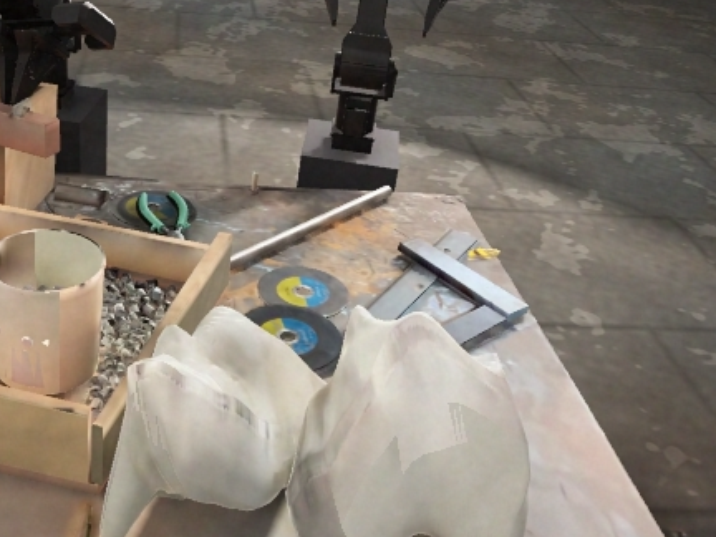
Please report the distance between the lens and the off-white plastic bag at 219,435.
Answer:
Approx. 25.0 inches
In this picture, how far from the camera is the steel try square at 469,324?
Answer:
Approx. 37.5 inches
For this image, determine the depth of the spot at pixel 55,19.
Answer:
Approx. 34.0 inches
Checking: how far is the spot at pixel 516,529 from my camera right now?
Answer:
Approx. 26.0 inches
quick q: the spot at pixel 143,401 farther from cam than the spot at pixel 93,362? Reply YES or NO.
Answer:
NO
Tell me the distance from the camera to the spot at pixel 512,531.
Answer:
Approx. 25.9 inches
What depth does the camera see the spot at pixel 60,340 at?
Answer:
Approx. 28.7 inches
Could you check if the spot at pixel 141,357 is closer to the camera than 20 inches? Reply YES or NO.
Answer:
NO
